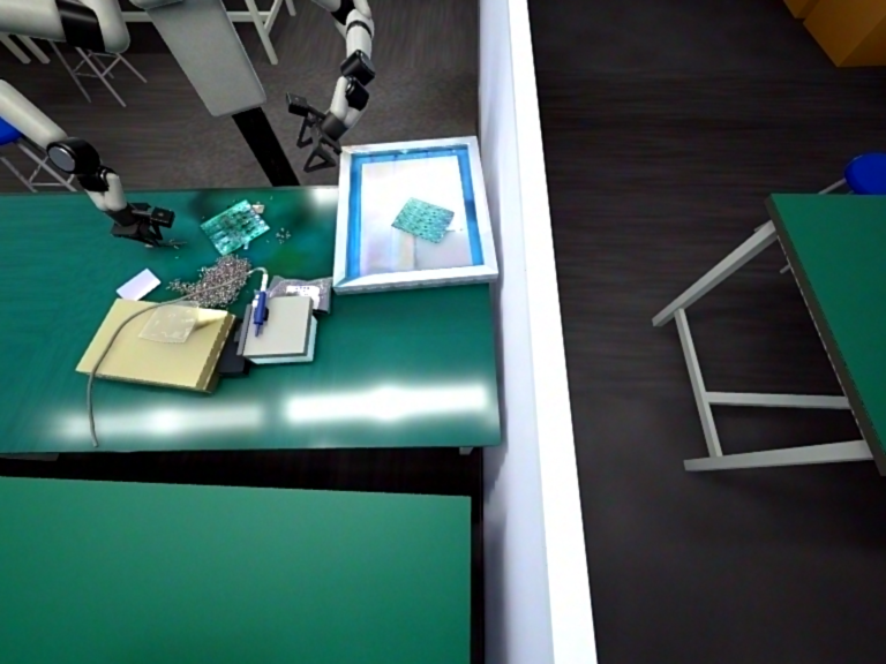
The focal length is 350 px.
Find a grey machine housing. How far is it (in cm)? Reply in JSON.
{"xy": [285, 324], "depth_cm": 83.0}
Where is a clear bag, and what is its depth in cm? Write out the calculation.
Position in the image: (170, 319)
Edge pixels: (147, 321), (195, 321)
Size in pixels = 195 - 147 = 48 px
Real size: about 11.3 cm
Depth = focal length * real size / size in pixels = 350 * 11.3 / 48 = 82.4 cm
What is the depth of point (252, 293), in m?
0.938
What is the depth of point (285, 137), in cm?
227.4
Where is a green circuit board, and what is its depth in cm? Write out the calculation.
Position in the image: (224, 224)
Edge pixels: (212, 240), (257, 213)
Size in pixels = sqrt((257 - 212)^2 + (240 - 213)^2) = 52 px
Real size: about 14.7 cm
Depth = focal length * real size / size in pixels = 350 * 14.7 / 52 = 98.9 cm
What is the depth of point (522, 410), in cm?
64.6
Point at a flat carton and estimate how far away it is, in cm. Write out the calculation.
Position in the image: (122, 364)
Edge pixels: (116, 337), (219, 351)
Size in pixels = sqrt((219 - 116)^2 + (351 - 337)^2) = 104 px
Real size: about 24.2 cm
Depth = focal length * real size / size in pixels = 350 * 24.2 / 104 = 81.4 cm
